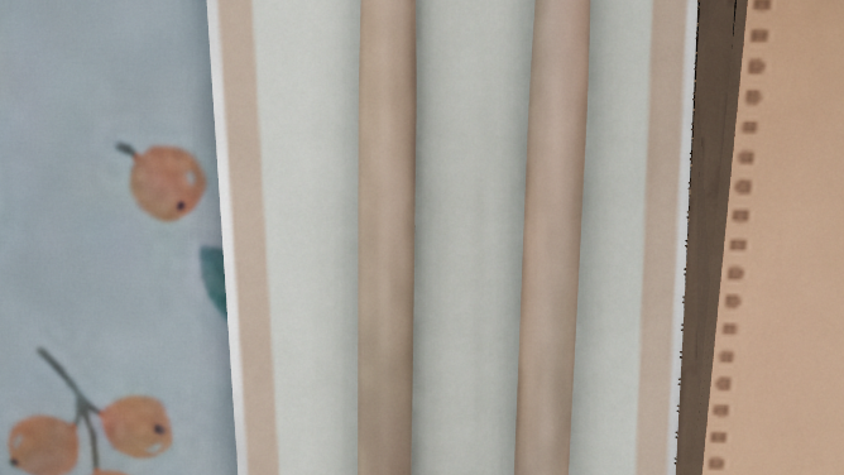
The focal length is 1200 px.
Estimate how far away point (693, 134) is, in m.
0.36
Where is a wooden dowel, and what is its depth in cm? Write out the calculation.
Location: (377, 433)
Opposite edges: (357, 310), (414, 310)
Size in the image = 414 - 357 = 57 px
True size ≈ 1.6 cm
Distance = focal length * true size / size in the image = 1200 * 1.6 / 57 = 33.7 cm
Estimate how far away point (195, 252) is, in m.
0.37
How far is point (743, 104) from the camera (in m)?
0.35
